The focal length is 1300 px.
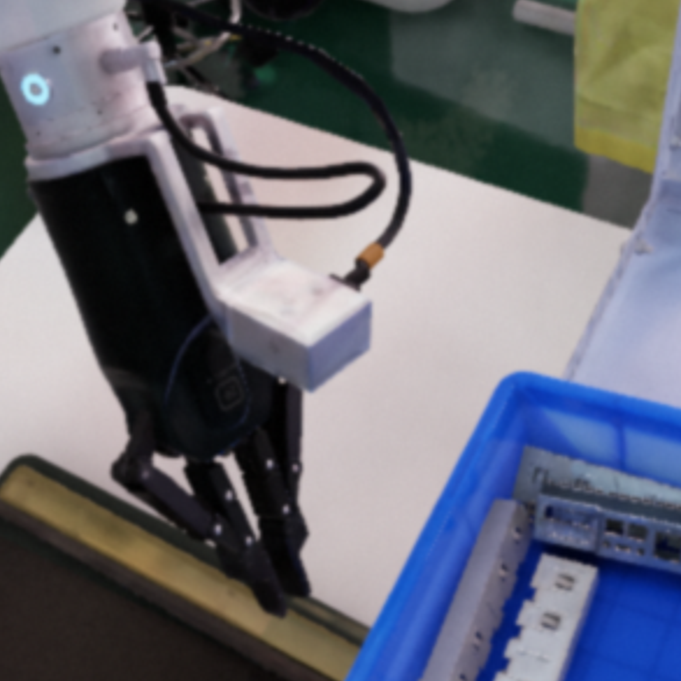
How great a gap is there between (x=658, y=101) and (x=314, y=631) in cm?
76.5

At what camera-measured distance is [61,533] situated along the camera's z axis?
1.021 meters

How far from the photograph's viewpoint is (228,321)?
0.557 meters

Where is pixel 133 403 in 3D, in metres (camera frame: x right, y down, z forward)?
(-0.096, 0.029, 0.608)

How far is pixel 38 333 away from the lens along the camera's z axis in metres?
1.199

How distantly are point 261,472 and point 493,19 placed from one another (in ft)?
6.097

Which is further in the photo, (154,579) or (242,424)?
(154,579)

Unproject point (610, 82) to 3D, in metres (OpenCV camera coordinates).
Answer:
(0.299, -0.285, 1.435)

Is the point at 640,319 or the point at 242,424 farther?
the point at 640,319

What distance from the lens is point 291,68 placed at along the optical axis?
232.9cm

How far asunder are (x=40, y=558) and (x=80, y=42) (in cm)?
56.4

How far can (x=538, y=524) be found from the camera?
26.62 inches

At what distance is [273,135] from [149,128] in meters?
0.775

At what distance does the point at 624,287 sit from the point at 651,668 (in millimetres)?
261

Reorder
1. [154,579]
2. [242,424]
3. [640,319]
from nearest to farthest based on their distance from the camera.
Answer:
[242,424] → [640,319] → [154,579]

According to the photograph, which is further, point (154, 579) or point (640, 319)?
point (154, 579)

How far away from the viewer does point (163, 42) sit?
2.200m

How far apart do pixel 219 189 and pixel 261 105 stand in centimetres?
102.8

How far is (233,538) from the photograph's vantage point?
62.9 centimetres

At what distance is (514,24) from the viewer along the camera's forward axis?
92.50 inches

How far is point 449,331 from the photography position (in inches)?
45.69

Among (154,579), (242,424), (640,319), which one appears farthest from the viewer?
(154,579)

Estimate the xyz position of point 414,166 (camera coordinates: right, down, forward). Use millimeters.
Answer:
(74, -171, 1282)
